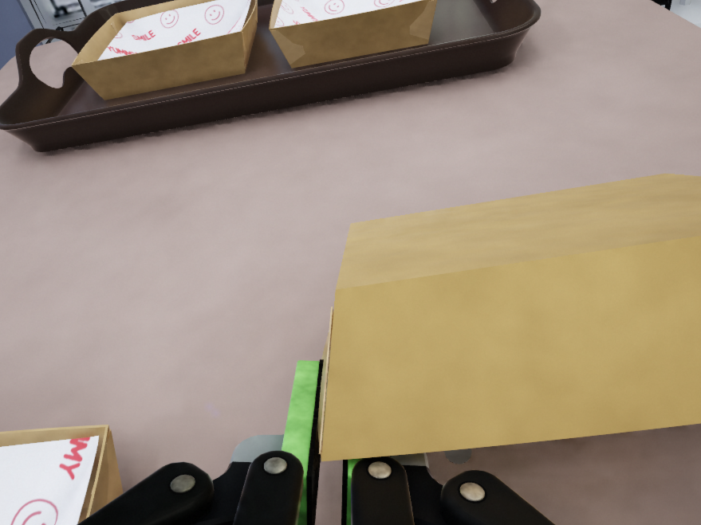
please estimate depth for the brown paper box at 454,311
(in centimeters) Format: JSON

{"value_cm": 11.8}

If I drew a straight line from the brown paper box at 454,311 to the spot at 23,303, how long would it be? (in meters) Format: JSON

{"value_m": 0.254}

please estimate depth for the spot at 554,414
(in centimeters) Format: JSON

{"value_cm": 11.4}

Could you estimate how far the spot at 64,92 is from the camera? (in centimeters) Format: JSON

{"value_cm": 48.1}

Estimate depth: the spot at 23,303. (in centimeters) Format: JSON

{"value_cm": 28.3}

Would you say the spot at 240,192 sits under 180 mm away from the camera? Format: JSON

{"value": false}

